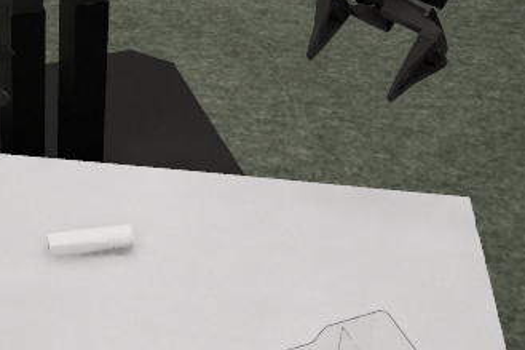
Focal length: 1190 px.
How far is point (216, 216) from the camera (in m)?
1.289
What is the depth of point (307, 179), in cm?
227.5
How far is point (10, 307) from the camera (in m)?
1.172
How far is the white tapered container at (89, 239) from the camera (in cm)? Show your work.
Real size ≈ 9.0 cm
Edge pixels: (48, 245), (134, 234)
Apparent size = √((134 − 48)² + (245 − 234)²) = 87 px
Distance = focal length × real size ÷ apparent size = 1190 × 9.0 ÷ 87 = 123.1 cm
